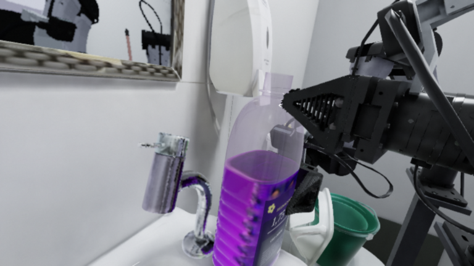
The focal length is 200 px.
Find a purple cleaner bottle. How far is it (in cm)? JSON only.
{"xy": [239, 233], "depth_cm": 25.6}
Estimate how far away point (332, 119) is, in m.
0.18
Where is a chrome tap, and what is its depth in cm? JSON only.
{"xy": [165, 194], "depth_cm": 18.6}
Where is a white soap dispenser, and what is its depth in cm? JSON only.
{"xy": [235, 45], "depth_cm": 37.3}
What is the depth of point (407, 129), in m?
0.15
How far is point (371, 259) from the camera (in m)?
0.96
